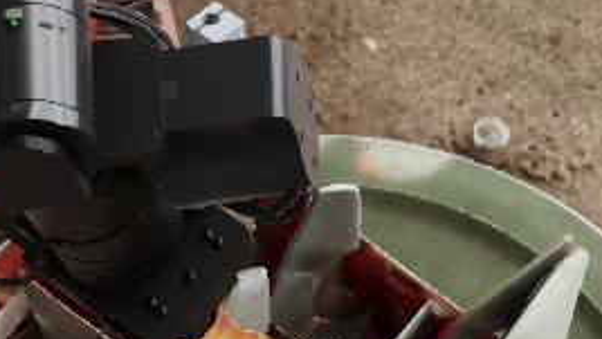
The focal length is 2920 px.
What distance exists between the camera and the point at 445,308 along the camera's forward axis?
1450 millimetres

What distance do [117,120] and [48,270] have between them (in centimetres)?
14.5

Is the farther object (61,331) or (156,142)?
(61,331)

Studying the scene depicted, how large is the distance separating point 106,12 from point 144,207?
8.6 cm

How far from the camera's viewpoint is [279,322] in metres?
1.465

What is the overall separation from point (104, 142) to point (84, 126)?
40mm

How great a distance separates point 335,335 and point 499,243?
123 millimetres

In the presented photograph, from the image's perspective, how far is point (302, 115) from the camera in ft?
3.804

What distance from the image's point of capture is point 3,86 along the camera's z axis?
1083mm

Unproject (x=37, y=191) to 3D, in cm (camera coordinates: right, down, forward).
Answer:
(-10.1, 0.9, 112.0)

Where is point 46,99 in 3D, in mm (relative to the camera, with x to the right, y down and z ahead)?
(-94, -26, 1084)

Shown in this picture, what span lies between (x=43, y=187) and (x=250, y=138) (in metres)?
0.084

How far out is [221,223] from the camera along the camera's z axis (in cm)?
124.7

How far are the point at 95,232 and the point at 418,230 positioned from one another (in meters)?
0.438

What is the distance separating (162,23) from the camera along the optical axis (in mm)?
1728

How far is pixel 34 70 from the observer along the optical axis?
108.7cm

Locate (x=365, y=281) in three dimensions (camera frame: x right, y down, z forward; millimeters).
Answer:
(33, 58, 1503)

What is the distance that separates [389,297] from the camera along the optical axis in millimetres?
1494

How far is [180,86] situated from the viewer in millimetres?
1136
